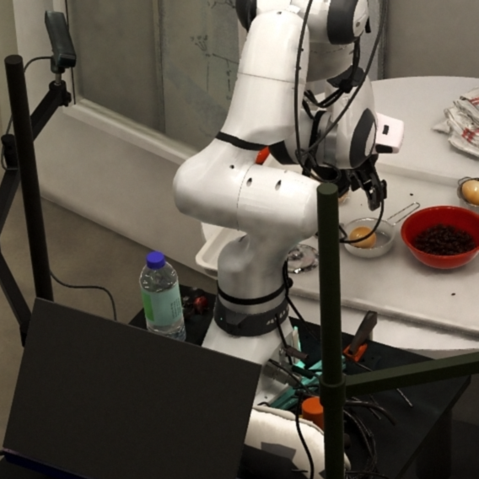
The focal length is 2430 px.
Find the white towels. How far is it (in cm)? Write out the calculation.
Position in the image: (463, 131)
Edge pixels: (452, 144), (470, 119)
Apparent span = sqrt((470 - 452)^2 + (144 - 119)^2) = 31 px
Actual span ≈ 6.2 cm
Depth = focal length * actual span / apparent span = 2430 * 6.2 / 31 = 486.0 cm
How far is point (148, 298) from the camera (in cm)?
412.8
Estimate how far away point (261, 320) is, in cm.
396.4
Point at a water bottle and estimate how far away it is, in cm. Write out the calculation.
Position in the image: (152, 280)
Edge pixels: (142, 299), (180, 294)
Apparent span = sqrt((180 - 142)^2 + (299 - 294)^2) = 38 px
Actual span ≈ 6.5 cm
Depth = focal length * actual span / apparent span = 2430 * 6.5 / 38 = 415.7 cm
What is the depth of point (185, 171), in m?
3.886
